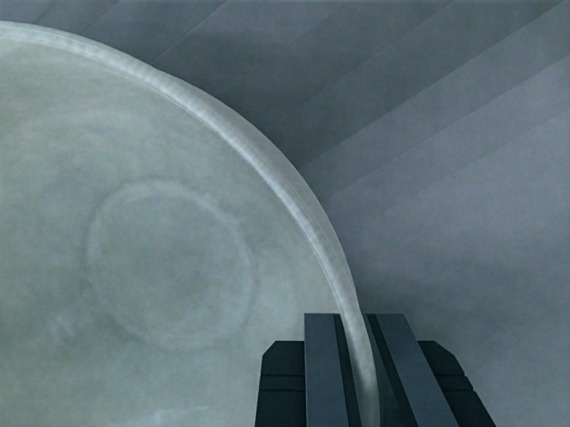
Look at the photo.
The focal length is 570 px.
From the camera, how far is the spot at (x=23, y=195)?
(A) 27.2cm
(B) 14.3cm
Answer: B
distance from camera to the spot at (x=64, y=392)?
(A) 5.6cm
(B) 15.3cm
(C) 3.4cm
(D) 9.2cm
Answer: B
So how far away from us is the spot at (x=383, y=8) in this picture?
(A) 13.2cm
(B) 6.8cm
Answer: A
